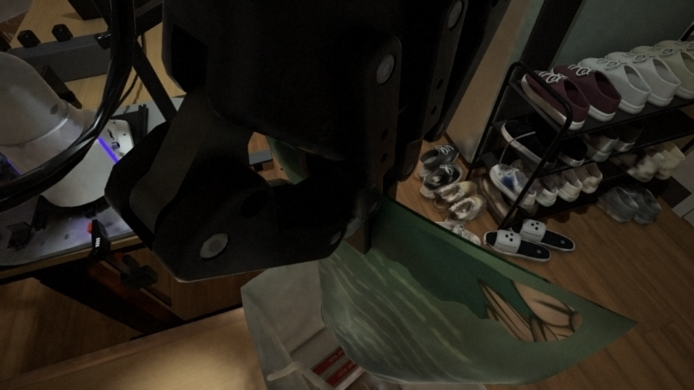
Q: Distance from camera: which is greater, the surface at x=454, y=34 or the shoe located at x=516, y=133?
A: shoe located at x=516, y=133
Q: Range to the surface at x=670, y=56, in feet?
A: 4
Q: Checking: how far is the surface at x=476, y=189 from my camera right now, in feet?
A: 5
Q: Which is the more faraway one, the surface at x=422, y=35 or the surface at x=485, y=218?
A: surface at x=485, y=218
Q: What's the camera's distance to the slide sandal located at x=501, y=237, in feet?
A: 5
